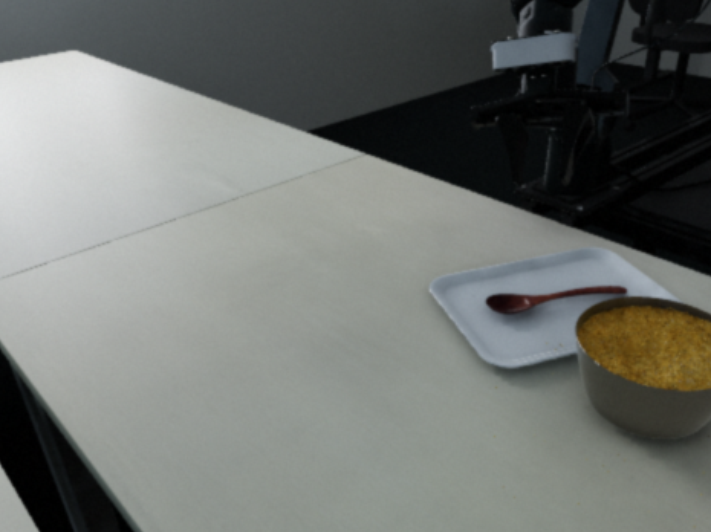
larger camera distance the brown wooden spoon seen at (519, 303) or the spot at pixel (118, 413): the brown wooden spoon seen at (519, 303)
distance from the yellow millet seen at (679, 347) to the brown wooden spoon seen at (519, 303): 0.210 meters
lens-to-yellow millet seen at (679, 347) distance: 0.627 meters
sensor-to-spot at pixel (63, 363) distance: 0.763 meters
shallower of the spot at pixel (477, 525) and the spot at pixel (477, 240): the spot at pixel (477, 525)
